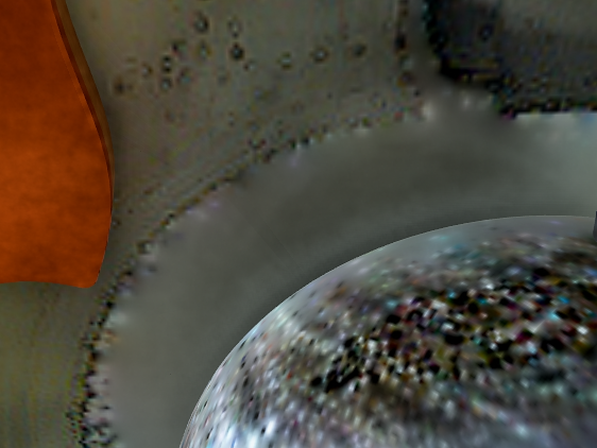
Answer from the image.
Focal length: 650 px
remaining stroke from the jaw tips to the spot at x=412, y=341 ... 1 in
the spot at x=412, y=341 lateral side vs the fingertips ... right
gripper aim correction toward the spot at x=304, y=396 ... right: 0 in / down: 2 in
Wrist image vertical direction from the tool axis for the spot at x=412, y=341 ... down
